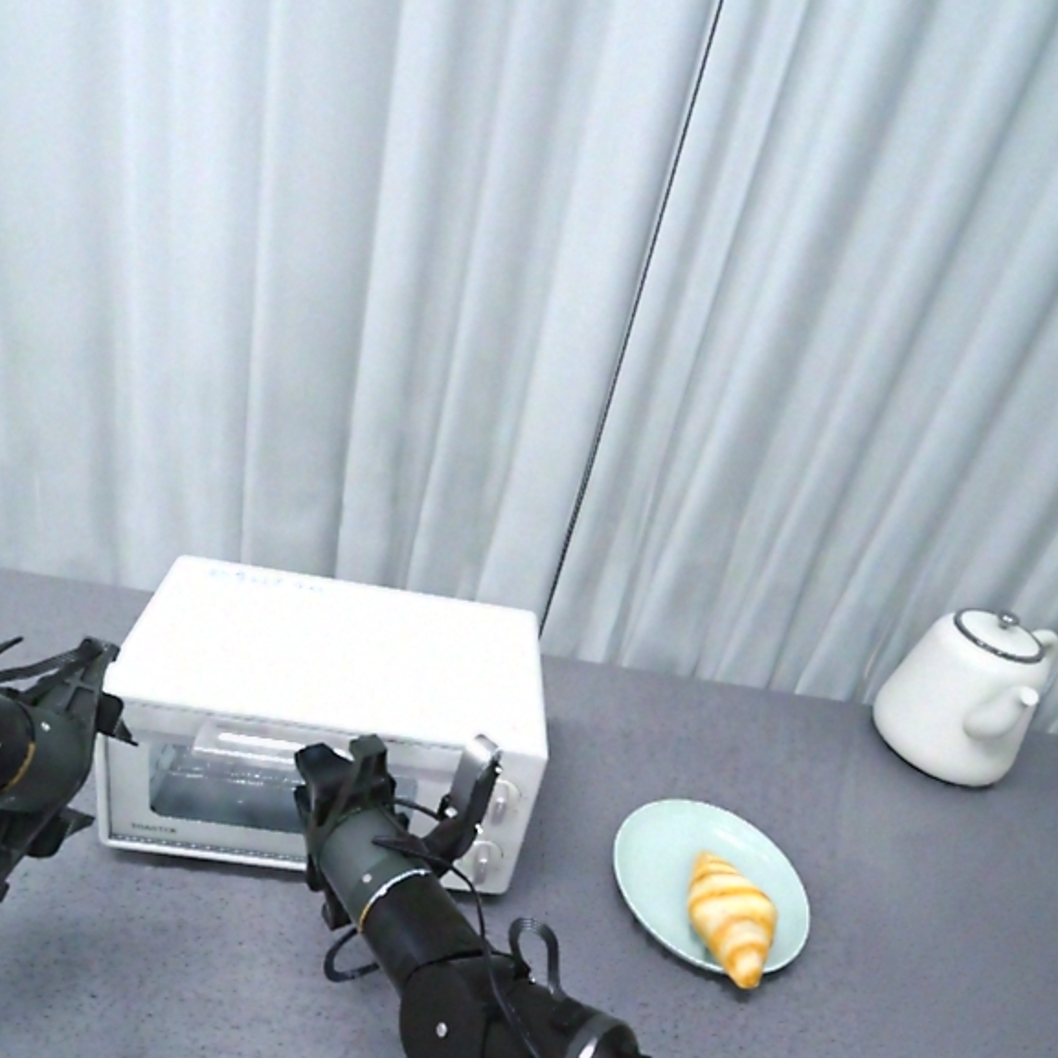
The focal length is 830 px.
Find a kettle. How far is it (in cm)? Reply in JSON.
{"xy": [943, 726], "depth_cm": 101.8}
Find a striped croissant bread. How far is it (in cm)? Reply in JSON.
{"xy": [750, 934], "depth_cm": 73.2}
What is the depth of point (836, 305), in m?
0.950
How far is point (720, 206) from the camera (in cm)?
87.3
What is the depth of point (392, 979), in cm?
48.2
